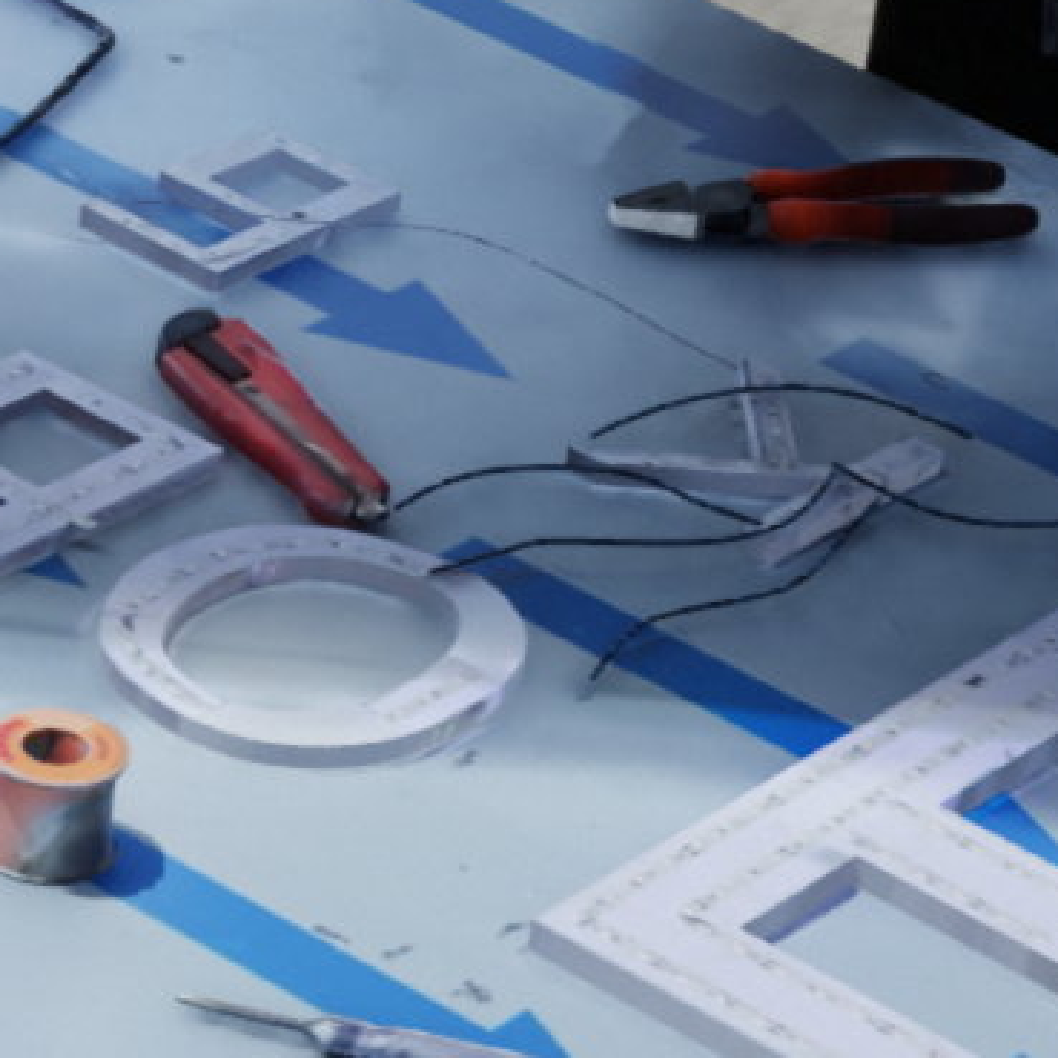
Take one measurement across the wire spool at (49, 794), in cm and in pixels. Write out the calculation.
Real size ~ 5.9 cm
Edge pixels: (40, 885), (59, 708)
Size in the image = sqrt((59 - 40)**2 + (885 - 708)**2) = 178 px
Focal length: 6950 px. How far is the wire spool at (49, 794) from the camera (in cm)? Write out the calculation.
Depth = focal length * real size / size in the image = 6950 * 5.9 / 178 = 230.4 cm
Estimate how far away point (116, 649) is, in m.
2.32
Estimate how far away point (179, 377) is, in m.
2.49
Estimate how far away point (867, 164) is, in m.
2.71
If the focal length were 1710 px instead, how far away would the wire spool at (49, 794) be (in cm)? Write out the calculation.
Depth = focal length * real size / size in the image = 1710 * 5.9 / 178 = 56.7 cm
